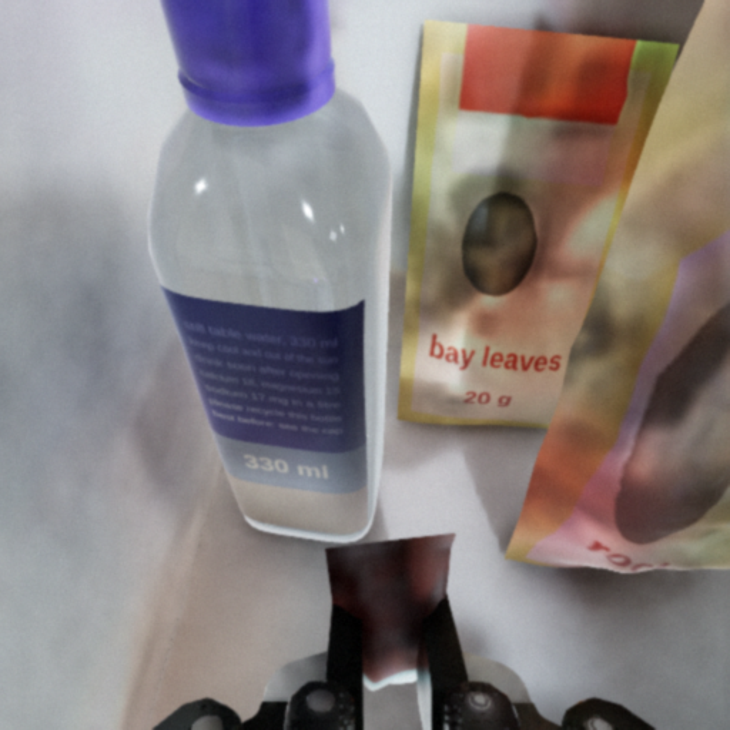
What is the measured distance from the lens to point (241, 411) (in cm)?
14.8

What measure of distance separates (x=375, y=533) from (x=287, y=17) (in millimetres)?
179

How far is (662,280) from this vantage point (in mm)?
117

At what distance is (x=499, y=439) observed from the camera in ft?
0.80

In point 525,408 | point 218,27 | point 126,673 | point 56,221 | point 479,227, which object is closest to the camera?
point 218,27

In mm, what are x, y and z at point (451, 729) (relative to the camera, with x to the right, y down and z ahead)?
(14, 60, 89)

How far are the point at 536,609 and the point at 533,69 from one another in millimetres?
185

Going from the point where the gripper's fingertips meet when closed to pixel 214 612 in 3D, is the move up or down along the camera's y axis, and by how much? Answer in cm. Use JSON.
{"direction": "down", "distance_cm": 2.5}

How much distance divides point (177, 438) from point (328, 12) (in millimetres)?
138

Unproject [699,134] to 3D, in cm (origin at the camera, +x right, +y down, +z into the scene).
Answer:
(6.5, -4.5, 10.4)

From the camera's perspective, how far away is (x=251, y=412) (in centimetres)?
14.8

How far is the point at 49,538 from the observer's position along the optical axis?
0.12m

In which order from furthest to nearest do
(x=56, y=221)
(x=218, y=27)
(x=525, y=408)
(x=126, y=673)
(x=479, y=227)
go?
(x=525, y=408) → (x=479, y=227) → (x=126, y=673) → (x=56, y=221) → (x=218, y=27)

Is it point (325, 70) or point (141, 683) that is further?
point (141, 683)

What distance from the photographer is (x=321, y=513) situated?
0.19 meters

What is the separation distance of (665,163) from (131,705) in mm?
201

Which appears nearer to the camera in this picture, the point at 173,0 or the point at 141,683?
the point at 173,0

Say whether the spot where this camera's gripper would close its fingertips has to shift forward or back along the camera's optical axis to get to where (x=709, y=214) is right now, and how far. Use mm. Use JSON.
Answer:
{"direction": "back", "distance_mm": 31}

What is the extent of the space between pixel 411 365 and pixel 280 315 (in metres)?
0.12

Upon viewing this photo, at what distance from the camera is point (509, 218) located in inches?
7.51

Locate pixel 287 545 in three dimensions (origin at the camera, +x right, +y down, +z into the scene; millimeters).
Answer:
(-31, 71, 213)

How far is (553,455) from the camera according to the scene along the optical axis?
15.6cm

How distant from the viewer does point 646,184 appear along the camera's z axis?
0.364 ft

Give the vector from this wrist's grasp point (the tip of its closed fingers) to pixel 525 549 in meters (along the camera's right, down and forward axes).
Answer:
(0.053, 0.004, 0.060)

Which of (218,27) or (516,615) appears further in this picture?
(516,615)

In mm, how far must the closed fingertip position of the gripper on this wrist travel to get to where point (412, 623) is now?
19

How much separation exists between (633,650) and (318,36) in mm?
210
